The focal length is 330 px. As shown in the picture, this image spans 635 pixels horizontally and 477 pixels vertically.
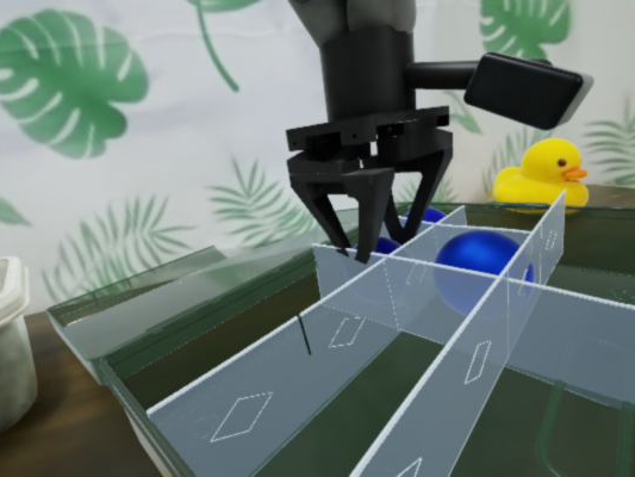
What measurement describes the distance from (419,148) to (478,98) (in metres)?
0.05

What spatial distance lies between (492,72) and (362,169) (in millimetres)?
75

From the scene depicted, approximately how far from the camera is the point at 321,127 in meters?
0.18

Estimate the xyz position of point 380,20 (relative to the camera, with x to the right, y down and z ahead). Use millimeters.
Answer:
(34, -117, 179)

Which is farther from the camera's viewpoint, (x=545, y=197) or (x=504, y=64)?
(x=545, y=197)

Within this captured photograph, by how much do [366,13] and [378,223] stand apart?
0.11m

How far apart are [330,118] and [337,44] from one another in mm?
41

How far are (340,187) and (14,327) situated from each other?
0.21 m

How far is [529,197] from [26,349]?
474mm

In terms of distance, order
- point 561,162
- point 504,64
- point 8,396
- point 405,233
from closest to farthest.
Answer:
point 504,64 < point 8,396 < point 405,233 < point 561,162

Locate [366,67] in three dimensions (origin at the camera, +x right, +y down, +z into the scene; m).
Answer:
(0.027, -0.095, 0.186)

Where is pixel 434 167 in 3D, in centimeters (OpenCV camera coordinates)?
(8.2, -4.9, 23.5)

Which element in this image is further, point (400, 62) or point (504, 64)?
point (400, 62)

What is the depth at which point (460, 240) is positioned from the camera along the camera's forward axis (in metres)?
0.21

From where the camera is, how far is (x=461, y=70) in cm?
17.1

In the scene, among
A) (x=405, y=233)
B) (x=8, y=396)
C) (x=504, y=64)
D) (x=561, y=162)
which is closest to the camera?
(x=504, y=64)

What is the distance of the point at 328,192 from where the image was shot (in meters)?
0.21

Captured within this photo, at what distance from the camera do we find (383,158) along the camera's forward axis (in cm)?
20.2

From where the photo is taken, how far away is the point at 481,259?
0.630 feet

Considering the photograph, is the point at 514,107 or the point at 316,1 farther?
the point at 316,1

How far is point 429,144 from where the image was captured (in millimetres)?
215

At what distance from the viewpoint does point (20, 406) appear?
0.604ft

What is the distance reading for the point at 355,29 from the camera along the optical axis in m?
0.19
